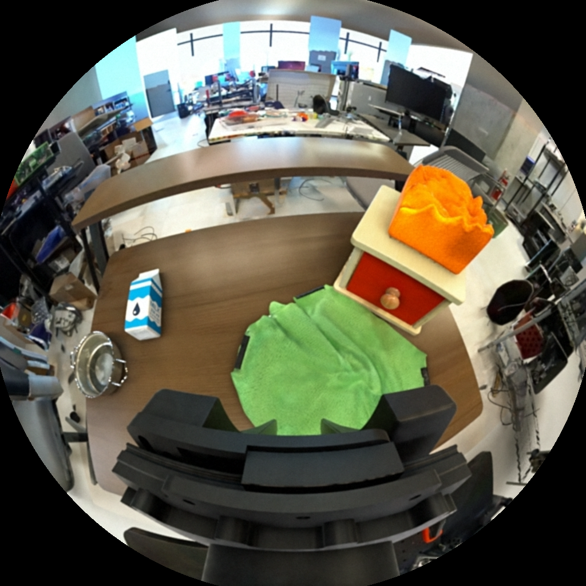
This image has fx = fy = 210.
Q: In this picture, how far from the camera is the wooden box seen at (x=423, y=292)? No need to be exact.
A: 0.21 metres
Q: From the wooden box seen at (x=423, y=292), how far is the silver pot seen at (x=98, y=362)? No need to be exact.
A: 0.47 metres
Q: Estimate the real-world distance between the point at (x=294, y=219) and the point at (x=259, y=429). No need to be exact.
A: 0.35 metres
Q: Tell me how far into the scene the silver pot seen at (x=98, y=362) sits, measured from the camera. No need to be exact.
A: 0.21 metres
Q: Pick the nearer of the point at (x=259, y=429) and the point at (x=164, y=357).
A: the point at (x=259, y=429)
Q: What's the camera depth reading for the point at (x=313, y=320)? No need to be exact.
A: 0.27 metres
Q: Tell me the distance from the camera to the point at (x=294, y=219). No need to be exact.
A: 0.37 metres
